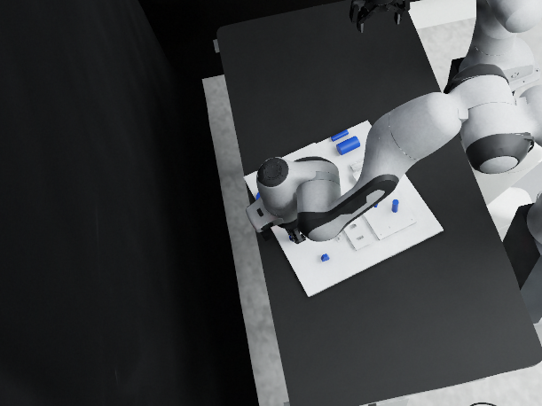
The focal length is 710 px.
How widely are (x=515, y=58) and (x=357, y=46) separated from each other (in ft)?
1.492

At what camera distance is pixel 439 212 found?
1.843 meters

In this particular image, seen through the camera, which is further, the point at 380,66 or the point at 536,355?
the point at 380,66

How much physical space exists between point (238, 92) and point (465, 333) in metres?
0.922

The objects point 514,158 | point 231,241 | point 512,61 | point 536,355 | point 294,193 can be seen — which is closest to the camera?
point 514,158

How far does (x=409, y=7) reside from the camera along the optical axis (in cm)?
172.2

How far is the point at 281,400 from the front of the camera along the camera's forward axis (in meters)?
2.593

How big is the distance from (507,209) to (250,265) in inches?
40.84

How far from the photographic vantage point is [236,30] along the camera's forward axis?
2.194 metres

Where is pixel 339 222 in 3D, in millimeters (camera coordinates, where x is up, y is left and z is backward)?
(-38, -141, -1471)

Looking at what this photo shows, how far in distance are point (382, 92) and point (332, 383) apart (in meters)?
0.839

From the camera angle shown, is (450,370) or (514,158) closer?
(514,158)

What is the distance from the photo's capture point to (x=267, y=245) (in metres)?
1.839

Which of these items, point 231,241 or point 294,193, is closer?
point 294,193

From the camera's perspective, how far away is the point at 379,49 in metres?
2.111

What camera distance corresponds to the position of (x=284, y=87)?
207.4cm

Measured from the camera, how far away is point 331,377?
1670mm

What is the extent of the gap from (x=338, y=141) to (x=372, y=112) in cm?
13.9

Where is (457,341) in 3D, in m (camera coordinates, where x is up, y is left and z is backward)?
(-0.321, -0.434, -1.684)

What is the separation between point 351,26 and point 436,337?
0.986 metres

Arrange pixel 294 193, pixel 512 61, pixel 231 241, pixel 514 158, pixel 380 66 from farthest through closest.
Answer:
pixel 231 241, pixel 380 66, pixel 512 61, pixel 294 193, pixel 514 158

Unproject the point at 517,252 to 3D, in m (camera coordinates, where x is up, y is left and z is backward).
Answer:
(-0.130, -0.660, -1.923)

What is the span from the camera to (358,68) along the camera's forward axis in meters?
2.083
